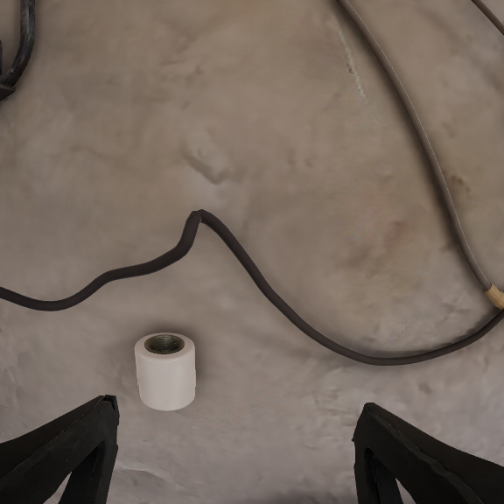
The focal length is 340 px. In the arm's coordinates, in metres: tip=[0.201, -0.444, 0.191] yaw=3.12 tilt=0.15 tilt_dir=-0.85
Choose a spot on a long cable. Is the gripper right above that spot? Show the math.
Long cable: pixel (414, 119)
Spot straight below the gripper: (260, 282)
Gap right in the image ≈ 0.098 m
Gap up in the image ≈ 0.118 m
Image right, in the arm's axes = (cos(yaw), sin(yaw)) = (cos(3.12), sin(3.12)) = (-1.000, 0.022)
Image up, in the arm's axes = (-sin(yaw), cos(yaw)) = (-0.022, -1.000)
Move = gap right * image right + gap up * image up = 0.098 * (-1.000, 0.022) + 0.118 * (-0.022, -1.000) = (-0.101, -0.116) m
Goal = tip + move = (0.201, -0.444) + (-0.101, -0.116) = (0.100, -0.560) m
Length of the move = sqrt((-0.101)^2 + (-0.116)^2) = 0.154 m
Lined up (within 0.02 m)? 0.154 >= 0.02, so no
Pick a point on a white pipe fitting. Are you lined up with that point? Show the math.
White pipe fitting: pixel (161, 355)
Spot straight below the gripper: (260, 282)
Gap right in the image ≈ -0.060 m
Gap up in the image ≈ -0.043 m
Image right, in the arm's axes = (cos(yaw), sin(yaw)) = (cos(3.12), sin(3.12)) = (-1.000, 0.022)
Image up, in the arm's axes = (-sin(yaw), cos(yaw)) = (-0.022, -1.000)
Move = gap right * image right + gap up * image up = -0.060 * (-1.000, 0.022) + (-0.043) * (-0.022, -1.000) = (0.061, 0.042) m
Goal = tip + move = (0.201, -0.444) + (0.061, 0.042) = (0.262, -0.402) m
Length of the move = sqrt(0.061^2 + 0.042^2) = 0.074 m
Lined up (within 0.02 m)? 0.074 >= 0.02, so no
